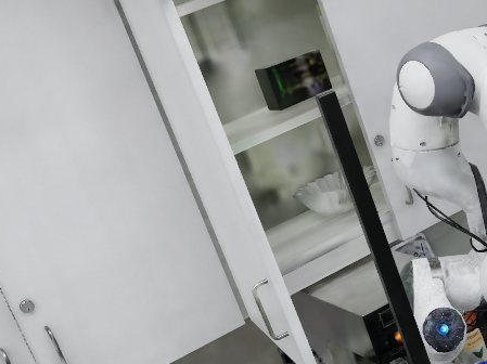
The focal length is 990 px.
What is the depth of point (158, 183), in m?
1.915
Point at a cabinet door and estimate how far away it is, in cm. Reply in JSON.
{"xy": [264, 304], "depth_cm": 180.7}
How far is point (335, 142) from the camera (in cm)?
122.3
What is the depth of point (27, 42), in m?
1.770
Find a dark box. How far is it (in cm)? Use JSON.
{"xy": [291, 80], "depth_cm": 220.0}
